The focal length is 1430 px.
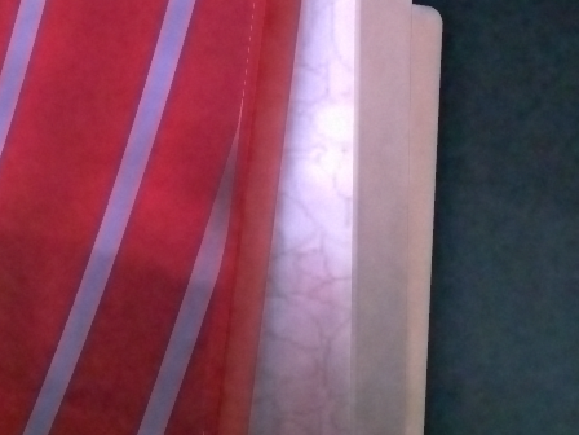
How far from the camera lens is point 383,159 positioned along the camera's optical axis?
0.092 meters

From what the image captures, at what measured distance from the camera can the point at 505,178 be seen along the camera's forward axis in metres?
0.136

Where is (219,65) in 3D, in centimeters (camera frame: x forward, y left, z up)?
(7.3, 0.4, 0.8)

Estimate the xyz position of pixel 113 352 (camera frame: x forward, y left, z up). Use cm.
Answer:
(7.6, 0.9, -0.7)

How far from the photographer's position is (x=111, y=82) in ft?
0.243

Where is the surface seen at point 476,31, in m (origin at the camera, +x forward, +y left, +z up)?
(0.135, -0.017, 0.017)

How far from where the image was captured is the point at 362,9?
0.275ft

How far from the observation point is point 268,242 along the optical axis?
0.082 metres

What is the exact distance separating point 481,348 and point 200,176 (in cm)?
7.0

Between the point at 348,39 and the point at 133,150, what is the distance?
1.6 centimetres

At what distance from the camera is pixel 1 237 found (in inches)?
3.00

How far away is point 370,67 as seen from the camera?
0.087 m

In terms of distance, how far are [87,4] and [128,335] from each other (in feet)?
0.058

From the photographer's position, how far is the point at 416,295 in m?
0.128

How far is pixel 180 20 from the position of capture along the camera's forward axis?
0.239ft
